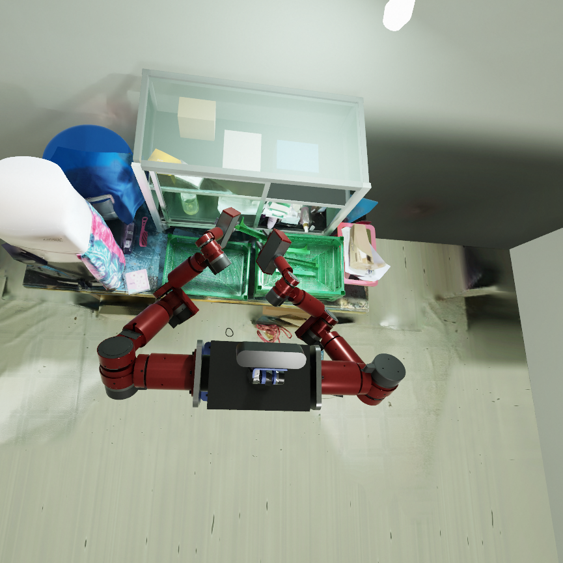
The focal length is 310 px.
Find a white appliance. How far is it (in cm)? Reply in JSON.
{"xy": [49, 211], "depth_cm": 90.8}
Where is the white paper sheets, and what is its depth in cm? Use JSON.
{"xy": [359, 273], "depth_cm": 150.7}
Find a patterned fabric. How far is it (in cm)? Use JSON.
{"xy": [106, 266], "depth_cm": 123.5}
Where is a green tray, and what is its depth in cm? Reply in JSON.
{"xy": [248, 247], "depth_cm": 154.4}
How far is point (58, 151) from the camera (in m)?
1.162
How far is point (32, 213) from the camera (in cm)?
90.0
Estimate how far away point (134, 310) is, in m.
1.999
